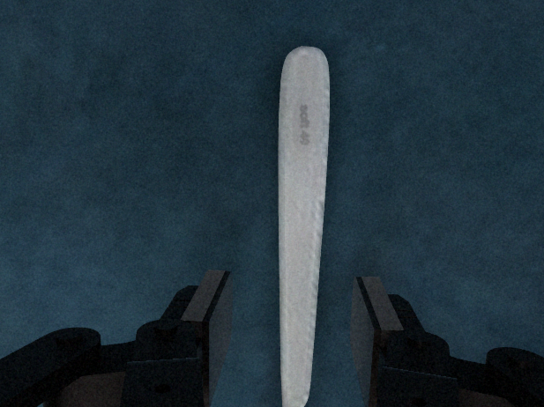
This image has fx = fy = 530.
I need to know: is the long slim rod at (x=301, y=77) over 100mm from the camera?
Yes
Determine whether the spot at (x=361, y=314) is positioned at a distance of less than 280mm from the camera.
Yes
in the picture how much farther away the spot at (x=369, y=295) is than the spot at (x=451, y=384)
51mm
